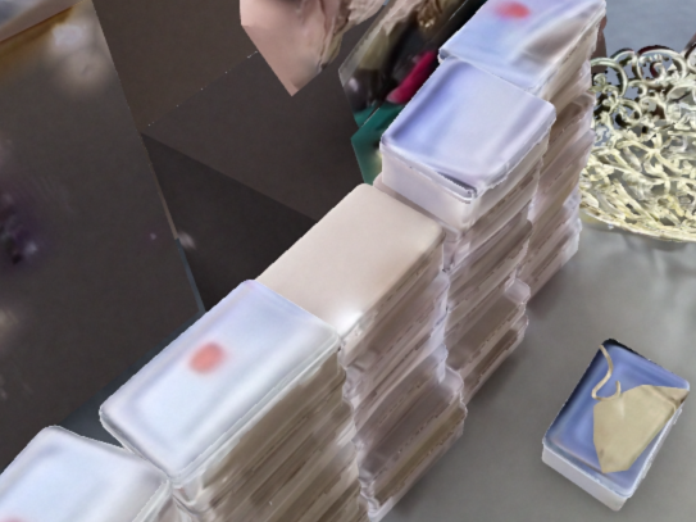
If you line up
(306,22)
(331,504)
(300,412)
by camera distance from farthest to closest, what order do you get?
(306,22)
(331,504)
(300,412)

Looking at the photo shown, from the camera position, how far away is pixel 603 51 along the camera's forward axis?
3.996 feet

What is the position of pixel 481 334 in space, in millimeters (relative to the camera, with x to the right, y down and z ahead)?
(97, 53, 602)

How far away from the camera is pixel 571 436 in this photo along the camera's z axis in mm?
568

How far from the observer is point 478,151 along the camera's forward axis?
459mm

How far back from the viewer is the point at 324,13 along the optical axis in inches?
40.76

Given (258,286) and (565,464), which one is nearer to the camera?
(258,286)

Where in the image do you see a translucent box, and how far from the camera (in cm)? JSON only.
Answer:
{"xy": [342, 426], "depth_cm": 44.8}

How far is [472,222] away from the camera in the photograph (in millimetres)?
463

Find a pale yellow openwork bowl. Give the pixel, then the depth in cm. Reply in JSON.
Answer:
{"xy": [637, 180], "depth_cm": 77.8}

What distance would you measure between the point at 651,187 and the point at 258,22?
0.520m

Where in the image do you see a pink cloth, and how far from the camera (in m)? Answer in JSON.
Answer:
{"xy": [301, 5], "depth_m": 1.021}

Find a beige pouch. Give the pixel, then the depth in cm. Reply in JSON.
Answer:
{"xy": [613, 416], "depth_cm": 56.5}

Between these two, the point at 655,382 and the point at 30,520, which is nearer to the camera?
the point at 30,520

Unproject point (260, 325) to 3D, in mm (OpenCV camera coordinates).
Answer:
(-42, 31, 397)

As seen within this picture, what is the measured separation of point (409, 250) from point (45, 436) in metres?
0.209

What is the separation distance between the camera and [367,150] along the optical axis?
3.315 feet

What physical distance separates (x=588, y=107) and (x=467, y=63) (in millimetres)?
136

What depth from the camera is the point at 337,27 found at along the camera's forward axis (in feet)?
3.431

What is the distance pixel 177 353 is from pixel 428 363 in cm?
20.3

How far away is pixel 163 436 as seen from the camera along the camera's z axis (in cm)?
35.7
